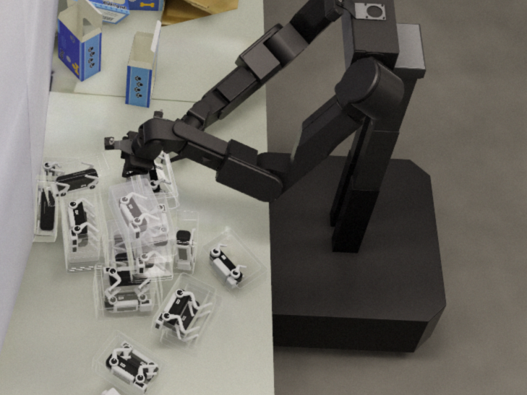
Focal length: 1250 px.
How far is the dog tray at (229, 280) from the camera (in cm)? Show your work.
Physical size ≈ 17.0 cm
Opposite edges: (212, 239), (255, 288)
Size in pixels = √((255 − 212)² + (288 − 239)²) = 65 px
Distance = focal length × physical size / size in pixels = 1250 × 17.0 / 65 = 326.9 cm
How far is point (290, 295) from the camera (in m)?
3.82
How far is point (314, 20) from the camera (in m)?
3.39
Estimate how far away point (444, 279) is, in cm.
418.0
